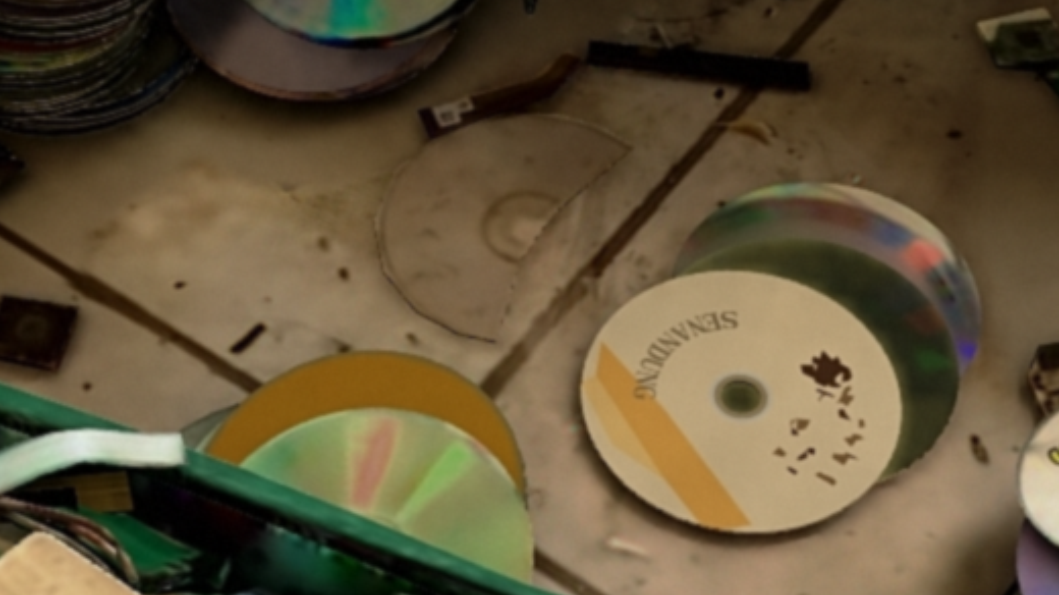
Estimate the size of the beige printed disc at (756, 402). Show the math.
Physical size ~ 12.0 cm
Edge pixels: (580, 402), (899, 402)
Apparent size = 899 - 580 = 319 px
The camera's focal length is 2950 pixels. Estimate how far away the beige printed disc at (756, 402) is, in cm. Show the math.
Distance from the camera = focal length * physical size / apparent size = 2950 * 12.0 / 319 = 111.0 cm
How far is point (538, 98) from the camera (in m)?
1.213
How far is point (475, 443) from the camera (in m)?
1.027
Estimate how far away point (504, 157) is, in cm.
119.4
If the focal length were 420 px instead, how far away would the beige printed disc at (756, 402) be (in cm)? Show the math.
Distance from the camera = focal length * physical size / apparent size = 420 * 12.0 / 319 = 15.8 cm
